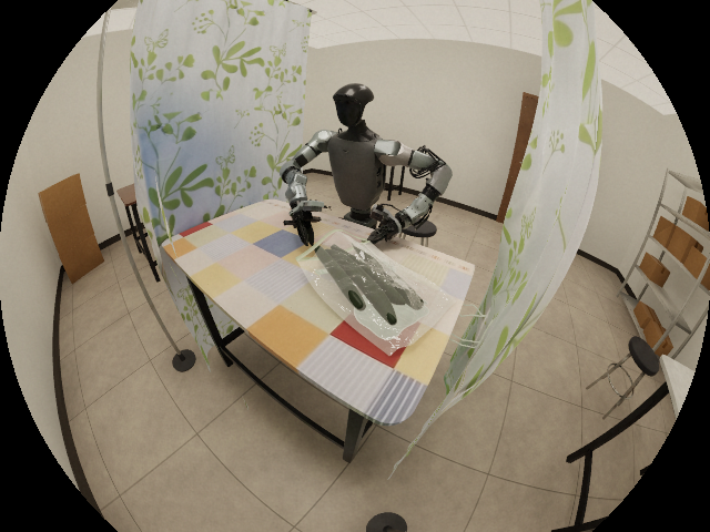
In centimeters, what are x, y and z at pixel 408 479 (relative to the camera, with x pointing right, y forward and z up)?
(22.4, 73.1, -88.8)

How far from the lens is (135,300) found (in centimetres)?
140.8

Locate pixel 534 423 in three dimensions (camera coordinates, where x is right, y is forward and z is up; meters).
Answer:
(0.966, 0.878, -0.852)

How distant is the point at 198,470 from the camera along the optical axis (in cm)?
63.4

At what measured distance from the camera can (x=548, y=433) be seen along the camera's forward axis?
2.640 ft

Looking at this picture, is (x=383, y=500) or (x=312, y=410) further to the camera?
(x=312, y=410)

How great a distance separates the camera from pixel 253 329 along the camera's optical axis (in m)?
0.468

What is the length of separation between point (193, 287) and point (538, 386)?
1894 mm

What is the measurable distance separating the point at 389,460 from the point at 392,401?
0.759 meters

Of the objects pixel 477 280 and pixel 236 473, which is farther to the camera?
pixel 477 280

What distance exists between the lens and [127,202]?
1196 millimetres

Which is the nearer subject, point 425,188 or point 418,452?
point 425,188

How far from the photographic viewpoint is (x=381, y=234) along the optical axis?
0.743 meters

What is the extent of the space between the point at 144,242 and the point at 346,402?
6.570ft

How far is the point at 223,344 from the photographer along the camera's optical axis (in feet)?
3.468

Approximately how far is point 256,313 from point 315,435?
75.2cm

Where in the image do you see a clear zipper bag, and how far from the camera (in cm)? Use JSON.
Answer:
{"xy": [388, 290], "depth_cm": 49.8}

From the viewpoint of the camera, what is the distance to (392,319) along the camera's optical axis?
1.560ft
